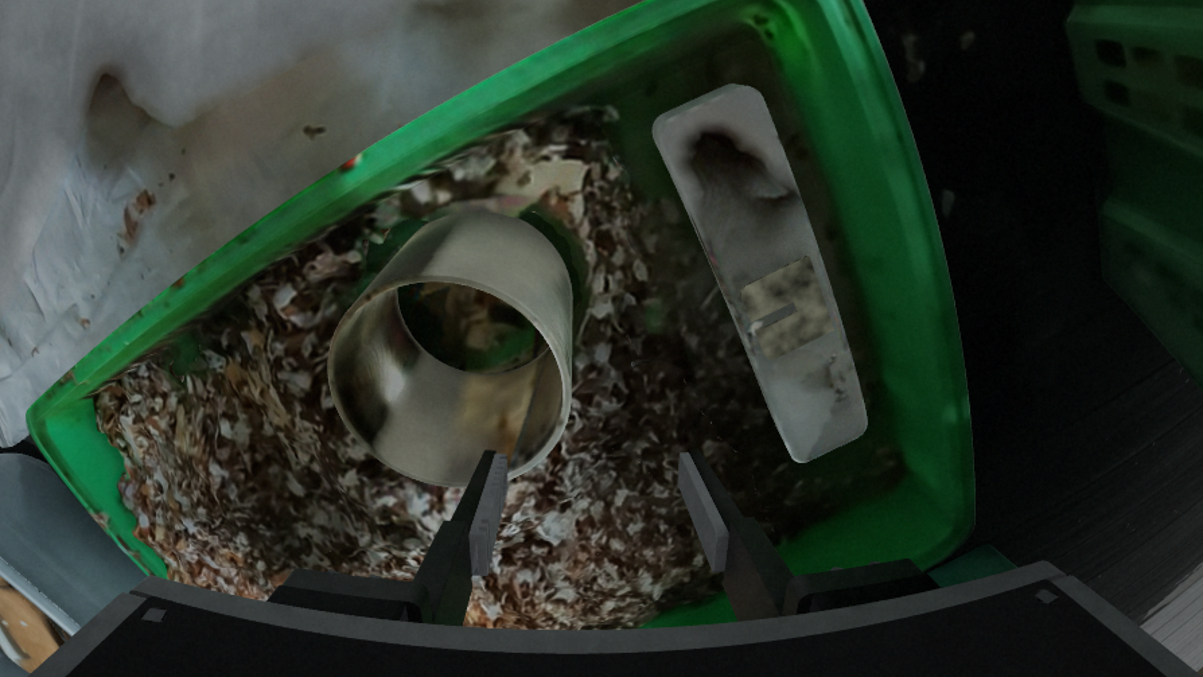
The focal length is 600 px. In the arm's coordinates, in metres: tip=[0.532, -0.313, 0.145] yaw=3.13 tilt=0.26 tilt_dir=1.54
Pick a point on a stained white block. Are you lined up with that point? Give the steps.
Stained white block: pixel (762, 207)
Going straight down, the gripper lands at: (585, 313)
Gap right in the picture ≈ 0.079 m
Gap up in the picture ≈ 0.060 m
Picture right, in the arm's axes = (cos(yaw), sin(yaw)) = (cos(3.13), sin(3.13)) = (-1.000, 0.012)
Picture up, in the arm's axes = (-sin(yaw), cos(yaw)) = (-0.012, -1.000)
Move = gap right × picture right + gap up × picture up = 0.079 × (-1.000, 0.012) + 0.060 × (-0.012, -1.000) = (-0.080, -0.059) m
New position = tip + move = (0.532, -0.313) + (-0.080, -0.059) = (0.452, -0.372) m
Length of the move = √((-0.080)² + (-0.059)²) = 0.099 m
Lined up (within 0.02 m)? 0.099 ≥ 0.02, so no
